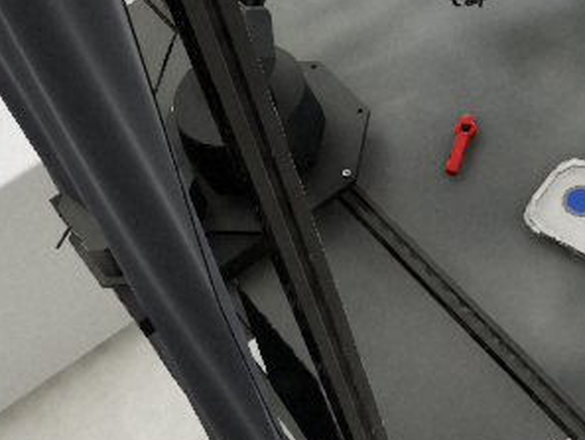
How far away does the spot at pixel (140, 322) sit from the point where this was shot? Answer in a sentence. Looking through the camera, the spot at pixel (140, 322) is about 107.5 cm away.
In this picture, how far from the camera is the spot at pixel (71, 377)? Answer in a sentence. From the viewpoint of this photo, the spot at pixel (71, 377) is 199.4 cm away.
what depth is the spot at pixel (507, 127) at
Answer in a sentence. As far as I can tell, the spot at pixel (507, 127) is 115.3 cm from the camera.
